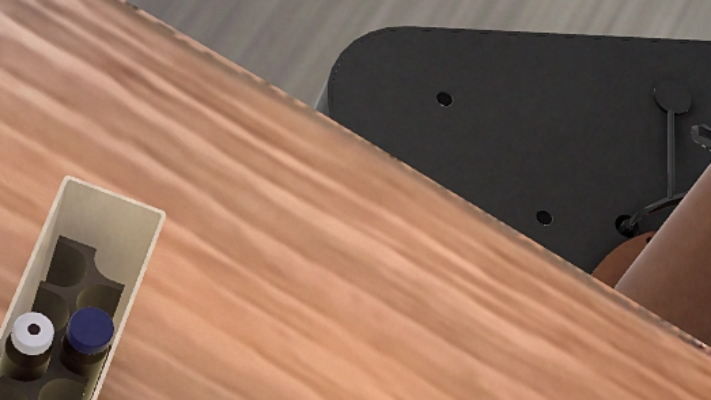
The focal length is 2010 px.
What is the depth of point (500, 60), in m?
1.394
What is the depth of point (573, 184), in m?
1.360
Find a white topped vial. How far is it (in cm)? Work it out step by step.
Location: (23, 357)
Edge pixels: (5, 340), (51, 353)
Size in pixels = √((51 − 5)² + (353 − 340)²) = 48 px
Actual size ≈ 1.3 cm
Distance from the camera = focal length × actual size / size in pixels = 2010 × 1.3 / 48 = 54.4 cm
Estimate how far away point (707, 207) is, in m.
1.157
